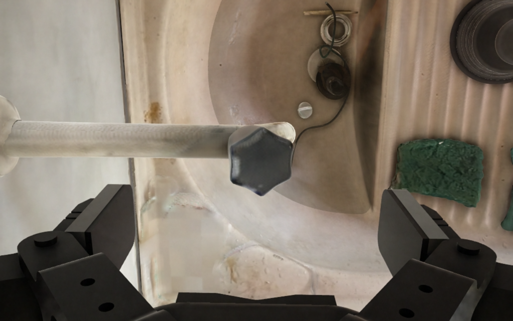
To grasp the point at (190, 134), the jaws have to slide left.
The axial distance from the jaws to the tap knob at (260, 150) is 5 cm.
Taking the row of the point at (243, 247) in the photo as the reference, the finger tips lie above it.
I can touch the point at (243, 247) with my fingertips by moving 2 cm left, 21 cm down and 35 cm forward.
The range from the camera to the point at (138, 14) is 47 cm.
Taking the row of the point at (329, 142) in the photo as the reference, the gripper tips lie below it.
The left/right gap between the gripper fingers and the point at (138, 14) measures 13 cm left.
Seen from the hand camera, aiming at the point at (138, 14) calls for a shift up.
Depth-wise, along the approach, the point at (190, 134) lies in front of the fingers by 8 cm.
